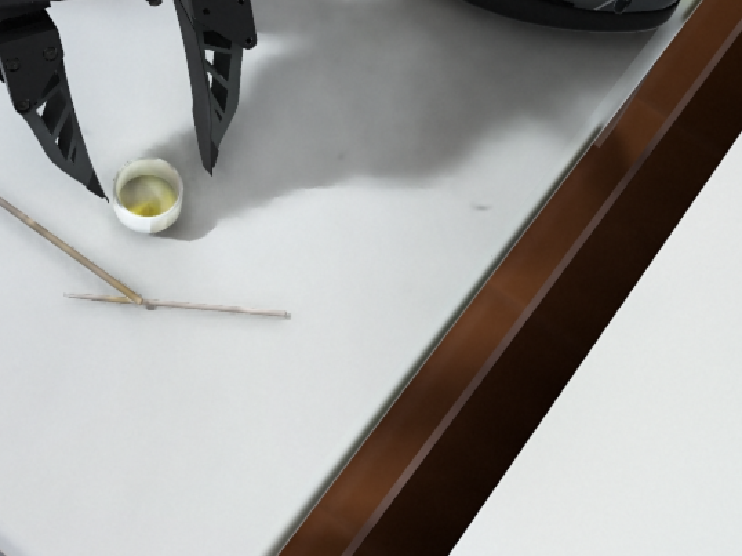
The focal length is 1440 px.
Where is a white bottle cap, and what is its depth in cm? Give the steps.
Location: (159, 197)
Edges: (148, 157), (148, 233)
Size in pixels = 233 - 157 = 76 px
True size ≈ 3.4 cm
Depth = focal length * true size / size in pixels = 1440 * 3.4 / 76 = 64.4 cm
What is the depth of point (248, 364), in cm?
63.5
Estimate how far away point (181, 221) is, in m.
0.659
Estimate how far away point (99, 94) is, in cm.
68.0
